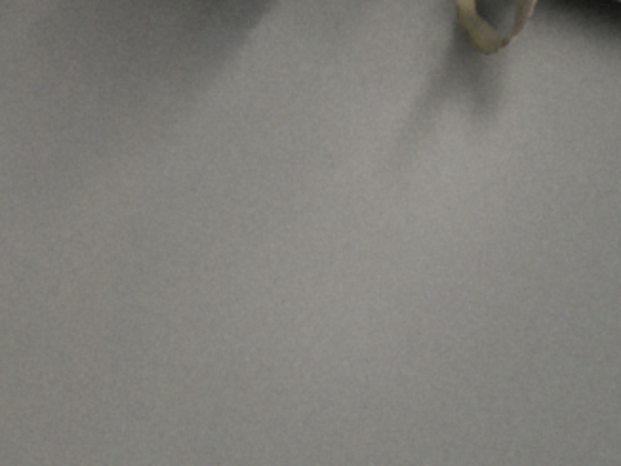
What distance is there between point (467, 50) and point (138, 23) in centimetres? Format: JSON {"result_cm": 11.8}
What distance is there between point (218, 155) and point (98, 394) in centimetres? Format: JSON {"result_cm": 8.9}
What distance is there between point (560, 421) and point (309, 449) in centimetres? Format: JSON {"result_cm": 7.1}
